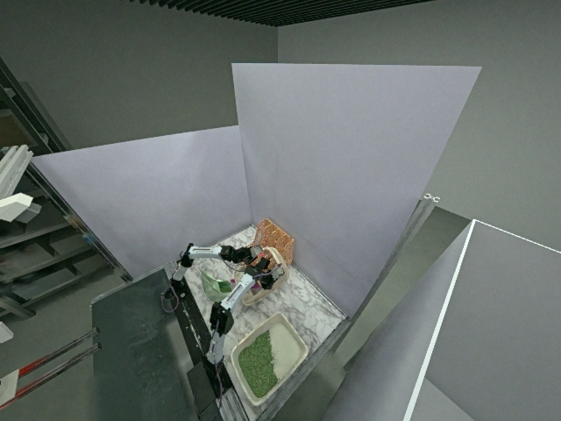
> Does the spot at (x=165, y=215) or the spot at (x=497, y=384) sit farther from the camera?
The spot at (x=165, y=215)
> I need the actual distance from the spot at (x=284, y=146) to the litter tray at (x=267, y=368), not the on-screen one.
~1215 mm
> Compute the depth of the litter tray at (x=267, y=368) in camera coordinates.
~974 mm
